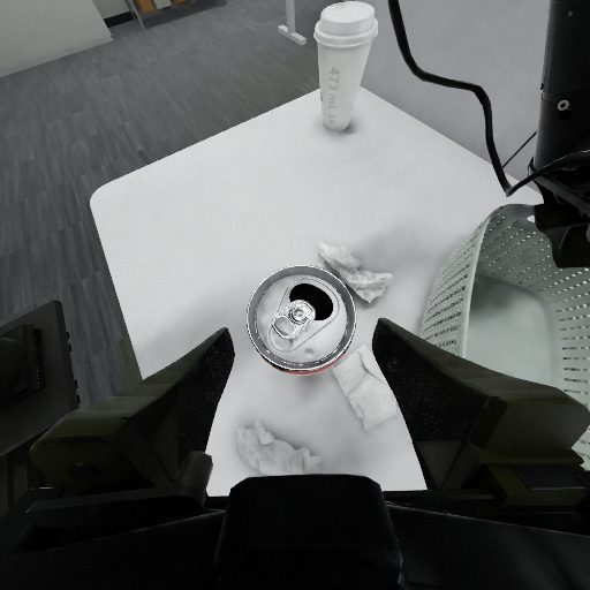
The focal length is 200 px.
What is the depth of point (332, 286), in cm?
10.6
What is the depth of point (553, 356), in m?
0.210
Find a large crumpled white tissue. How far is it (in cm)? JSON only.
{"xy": [250, 440], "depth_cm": 18.6}
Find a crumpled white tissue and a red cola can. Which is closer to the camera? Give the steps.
Crumpled white tissue: pixel (347, 271), depth ≈ 25.2 cm
Red cola can: pixel (318, 310), depth ≈ 11.4 cm
Compare the depths: 11.4 < 25.2
Closer to the camera: red cola can
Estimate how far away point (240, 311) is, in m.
0.256
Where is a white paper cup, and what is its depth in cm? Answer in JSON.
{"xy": [339, 100], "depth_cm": 33.5}
